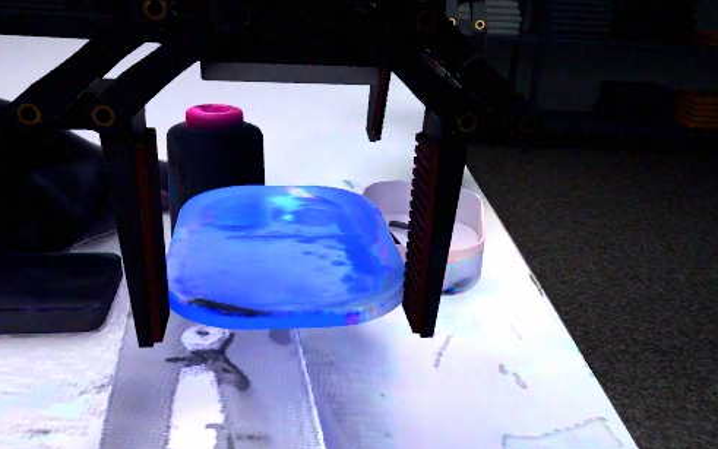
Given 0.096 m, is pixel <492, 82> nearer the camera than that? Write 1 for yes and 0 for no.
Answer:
0
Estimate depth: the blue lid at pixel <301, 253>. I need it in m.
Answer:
0.274 m
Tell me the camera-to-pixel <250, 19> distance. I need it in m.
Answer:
0.188 m
